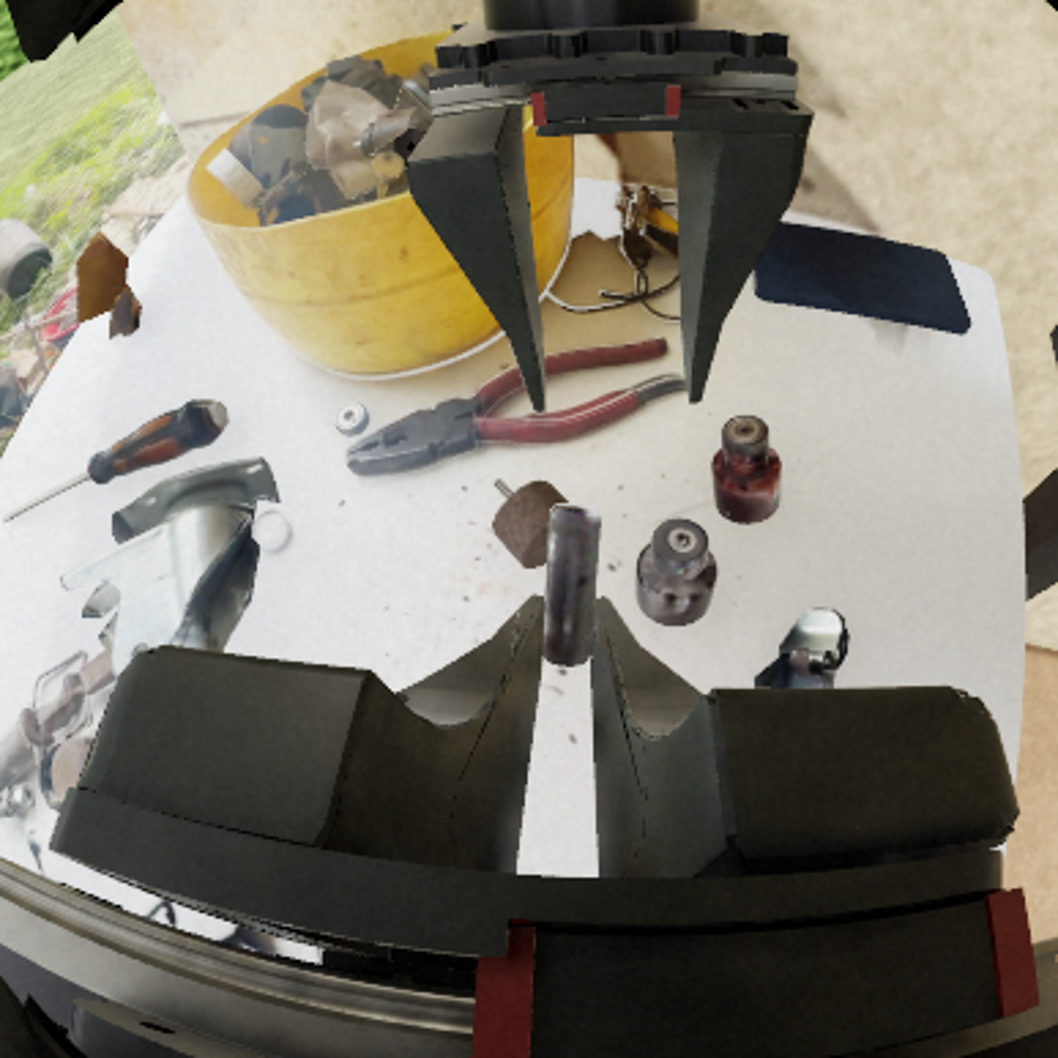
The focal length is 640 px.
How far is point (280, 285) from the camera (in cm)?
27.2
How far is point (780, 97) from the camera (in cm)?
11.3
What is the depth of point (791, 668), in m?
0.257
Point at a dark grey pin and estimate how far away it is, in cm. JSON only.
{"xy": [572, 583], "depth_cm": 14.3}
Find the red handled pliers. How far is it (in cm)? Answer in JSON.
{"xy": [441, 427], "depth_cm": 33.1}
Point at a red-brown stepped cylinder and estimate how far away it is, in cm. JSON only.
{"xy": [734, 471], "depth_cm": 29.4}
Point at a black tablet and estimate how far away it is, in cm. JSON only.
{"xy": [832, 272], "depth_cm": 38.3}
